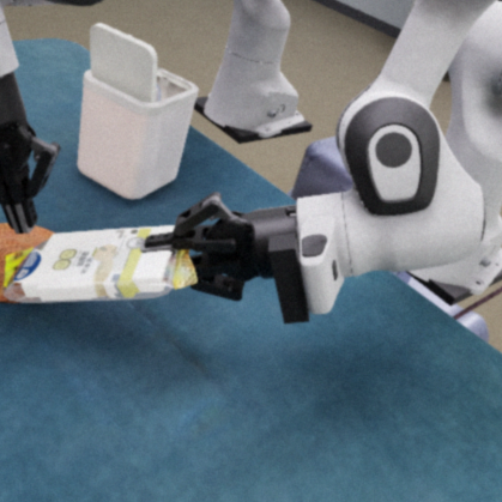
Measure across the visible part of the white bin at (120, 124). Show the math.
True size ~ 16.7 cm
Opposite edges: (82, 102), (187, 129)
Apparent size = sqrt((187 - 82)**2 + (129 - 102)**2) = 108 px
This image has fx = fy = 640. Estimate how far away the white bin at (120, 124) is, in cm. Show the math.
Distance = focal length * true size / apparent size = 640 * 16.7 / 108 = 99.0 cm
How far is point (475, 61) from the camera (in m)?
0.841
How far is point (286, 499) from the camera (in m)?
0.614
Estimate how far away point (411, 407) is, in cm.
74.7
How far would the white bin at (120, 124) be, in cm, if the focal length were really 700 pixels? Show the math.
Distance = focal length * true size / apparent size = 700 * 16.7 / 108 = 108.2 cm
